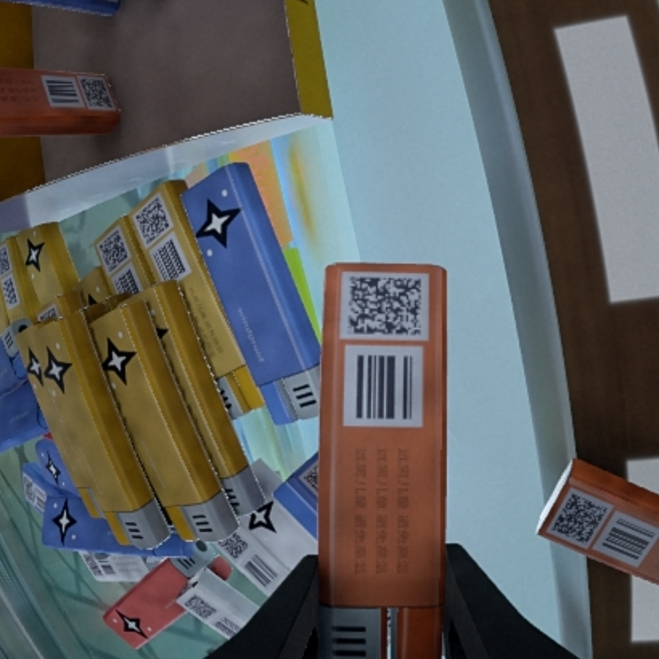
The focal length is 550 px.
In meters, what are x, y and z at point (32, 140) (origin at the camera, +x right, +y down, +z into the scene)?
(-0.137, -0.085, 0.215)

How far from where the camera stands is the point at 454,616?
8.2 centimetres

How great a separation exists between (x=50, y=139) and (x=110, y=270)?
0.078 m

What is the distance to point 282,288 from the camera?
0.162 m

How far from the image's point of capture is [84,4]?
164 millimetres

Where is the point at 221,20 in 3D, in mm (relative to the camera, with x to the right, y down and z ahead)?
(-39, -102, 159)

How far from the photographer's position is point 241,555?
0.202 meters

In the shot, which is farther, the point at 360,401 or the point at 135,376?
the point at 135,376

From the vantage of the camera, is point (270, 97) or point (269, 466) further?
point (269, 466)

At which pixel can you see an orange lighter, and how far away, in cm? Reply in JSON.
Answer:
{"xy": [399, 322], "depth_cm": 10.4}

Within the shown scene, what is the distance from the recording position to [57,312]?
200 millimetres

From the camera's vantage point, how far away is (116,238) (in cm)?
19.0

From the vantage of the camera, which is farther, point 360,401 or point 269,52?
point 269,52

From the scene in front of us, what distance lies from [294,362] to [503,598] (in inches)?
4.07

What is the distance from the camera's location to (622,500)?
125 mm

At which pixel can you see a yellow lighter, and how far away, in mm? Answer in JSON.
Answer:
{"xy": [179, 478], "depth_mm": 169}

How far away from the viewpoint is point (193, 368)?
0.568 feet

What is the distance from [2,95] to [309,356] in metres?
0.133

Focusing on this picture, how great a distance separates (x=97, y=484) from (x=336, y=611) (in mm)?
115
